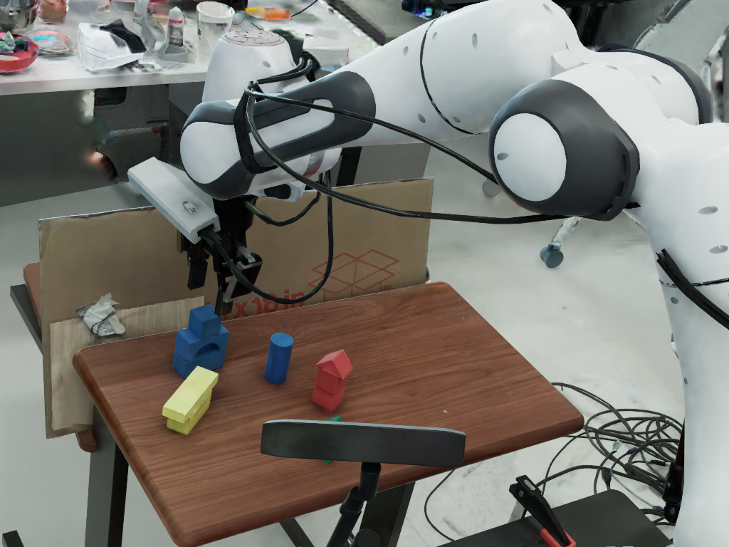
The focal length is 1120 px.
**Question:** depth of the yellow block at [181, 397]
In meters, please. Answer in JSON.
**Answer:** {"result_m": 1.31}

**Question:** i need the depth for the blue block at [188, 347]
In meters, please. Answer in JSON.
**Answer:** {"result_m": 1.38}

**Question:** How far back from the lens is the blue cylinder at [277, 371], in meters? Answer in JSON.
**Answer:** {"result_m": 1.43}

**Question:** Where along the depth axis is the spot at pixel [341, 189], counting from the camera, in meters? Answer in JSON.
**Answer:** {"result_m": 1.59}

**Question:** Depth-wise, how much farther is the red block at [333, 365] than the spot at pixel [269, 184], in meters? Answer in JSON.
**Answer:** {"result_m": 0.23}

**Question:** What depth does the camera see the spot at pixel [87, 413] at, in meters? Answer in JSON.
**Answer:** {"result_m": 1.48}

